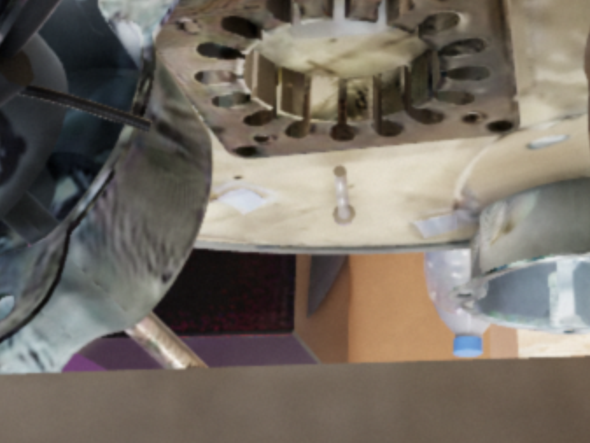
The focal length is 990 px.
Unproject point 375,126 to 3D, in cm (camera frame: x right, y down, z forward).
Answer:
(2.0, -2.3, 24.8)

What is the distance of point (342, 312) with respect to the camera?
1.221m

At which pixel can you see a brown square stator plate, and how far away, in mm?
(473, 46), 214 mm

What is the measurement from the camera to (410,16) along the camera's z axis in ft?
0.661

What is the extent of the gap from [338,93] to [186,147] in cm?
9.6

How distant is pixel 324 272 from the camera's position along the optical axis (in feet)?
3.591

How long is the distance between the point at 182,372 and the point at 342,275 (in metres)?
1.160

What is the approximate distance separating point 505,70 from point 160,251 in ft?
0.319

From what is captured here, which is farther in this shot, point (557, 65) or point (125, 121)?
point (557, 65)

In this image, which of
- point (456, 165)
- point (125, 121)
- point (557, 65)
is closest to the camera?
point (125, 121)

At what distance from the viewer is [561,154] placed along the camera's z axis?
286 mm

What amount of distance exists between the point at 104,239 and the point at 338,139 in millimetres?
113

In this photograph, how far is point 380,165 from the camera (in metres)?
0.295

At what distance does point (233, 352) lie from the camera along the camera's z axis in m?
1.041

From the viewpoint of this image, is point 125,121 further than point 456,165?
No

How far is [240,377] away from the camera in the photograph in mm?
78

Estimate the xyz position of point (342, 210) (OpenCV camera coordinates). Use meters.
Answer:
(0.015, -0.003, 0.316)

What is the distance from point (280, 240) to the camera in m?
0.356
